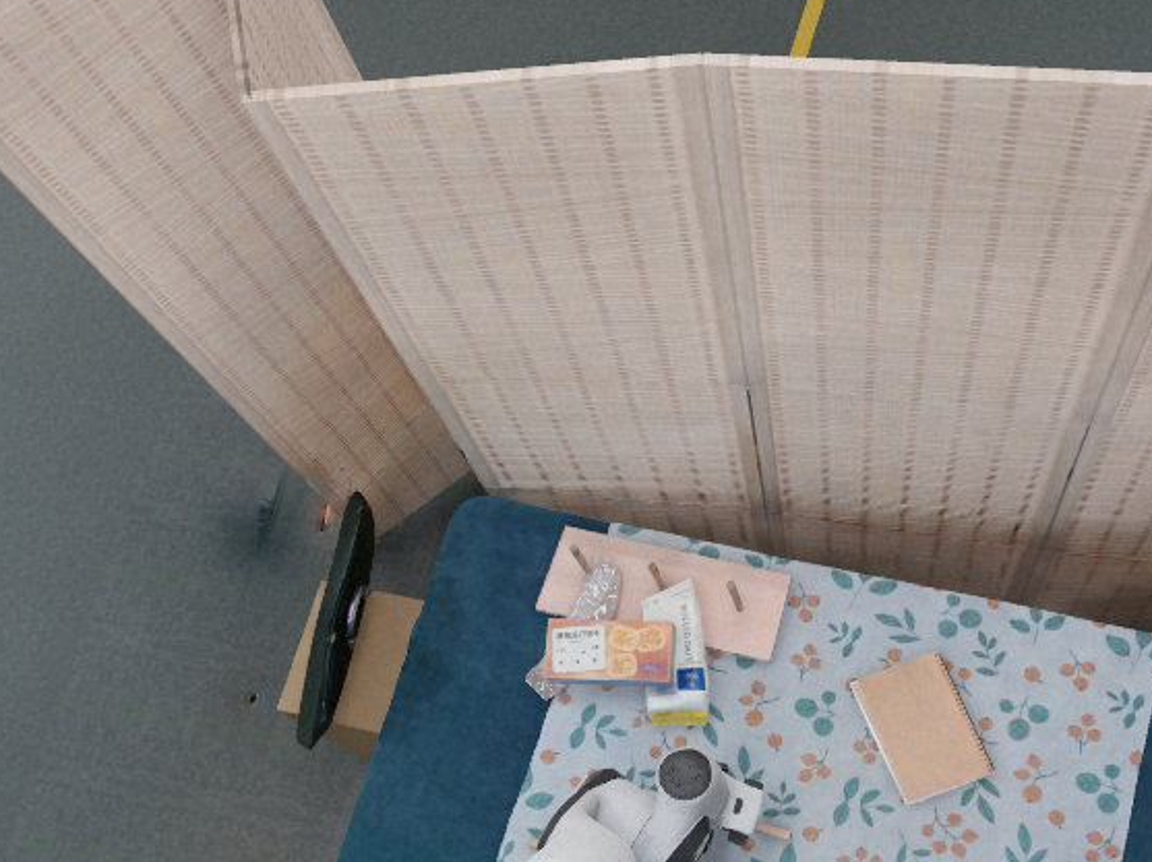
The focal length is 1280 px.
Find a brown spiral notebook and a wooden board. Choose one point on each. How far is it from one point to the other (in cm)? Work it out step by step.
Brown spiral notebook: pixel (921, 730), depth ≈ 197.9 cm
Wooden board: pixel (731, 588), depth ≈ 197.1 cm
Gap across the image ≈ 36.8 cm
Depth gap = 197.9 - 197.1 = 0.8 cm
Distance = √(gap across the image² + depth gap²) = √(36.8² + 0.8²) = 36.8 cm
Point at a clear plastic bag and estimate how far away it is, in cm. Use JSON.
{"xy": [586, 606], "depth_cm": 210.1}
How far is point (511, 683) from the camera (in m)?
2.119
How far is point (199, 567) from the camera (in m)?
3.133
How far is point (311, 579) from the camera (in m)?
3.076
